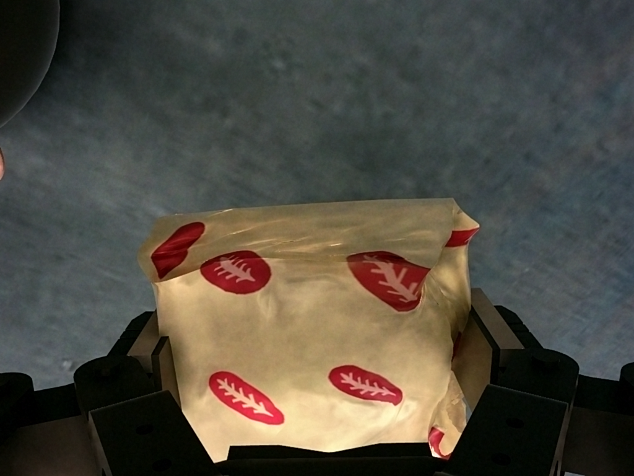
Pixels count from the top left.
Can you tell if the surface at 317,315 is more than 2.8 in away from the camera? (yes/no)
yes

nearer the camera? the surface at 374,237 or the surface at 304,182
surface at 374,237

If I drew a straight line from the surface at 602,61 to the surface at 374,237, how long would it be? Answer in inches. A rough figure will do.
5

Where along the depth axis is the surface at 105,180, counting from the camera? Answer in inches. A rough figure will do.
8

